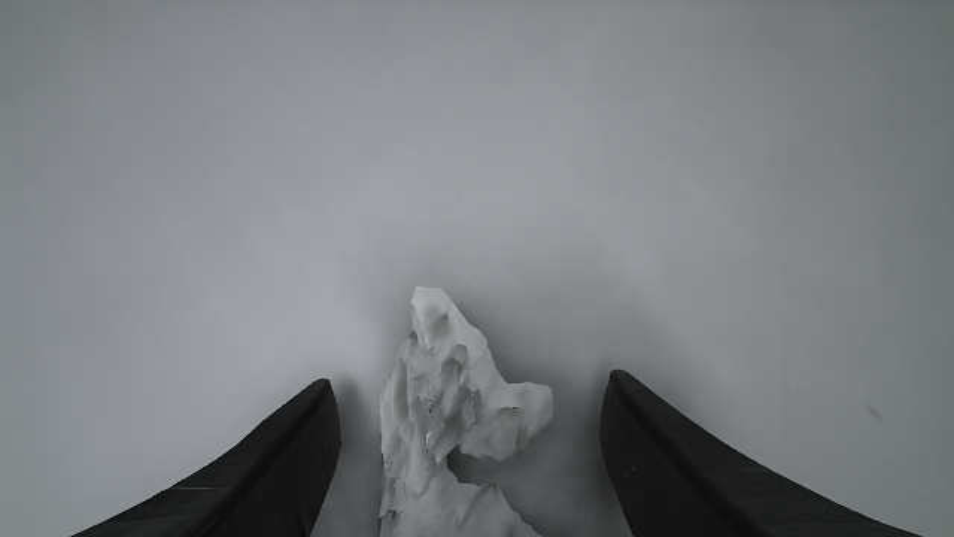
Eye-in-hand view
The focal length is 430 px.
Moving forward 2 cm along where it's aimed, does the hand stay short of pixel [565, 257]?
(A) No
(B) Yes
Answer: (B)
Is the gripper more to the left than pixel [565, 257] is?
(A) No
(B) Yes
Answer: (B)
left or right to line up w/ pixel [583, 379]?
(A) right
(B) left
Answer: (A)
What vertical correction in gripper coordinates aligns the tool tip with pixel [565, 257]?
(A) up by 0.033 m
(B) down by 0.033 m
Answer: (A)
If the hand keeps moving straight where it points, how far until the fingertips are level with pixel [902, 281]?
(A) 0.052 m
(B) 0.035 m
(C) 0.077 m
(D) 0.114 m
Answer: (B)
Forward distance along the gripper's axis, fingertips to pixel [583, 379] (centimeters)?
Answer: 1.6 cm
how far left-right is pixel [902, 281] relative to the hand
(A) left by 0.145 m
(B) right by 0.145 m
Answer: (B)
